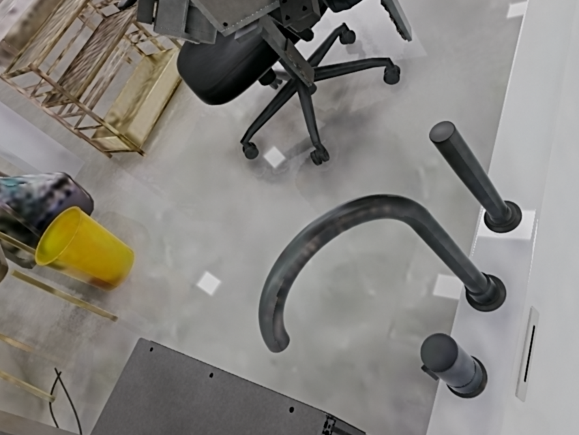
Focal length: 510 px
<question>width of the knob located at column 445, row 354? No need to be exact.</question>
<answer>4 centimeters</answer>
<question>Tell me the distance from the viewpoint to the hand shower. No need to be exact.</question>
<answer>53 centimeters</answer>
<question>Which sits in front relative to the camera, the black faucet spout or the knob located at column 445, row 354?</question>
<answer>the black faucet spout</answer>
<question>How wide does the hand shower measure? No need to be exact.</question>
<answer>3 centimeters</answer>
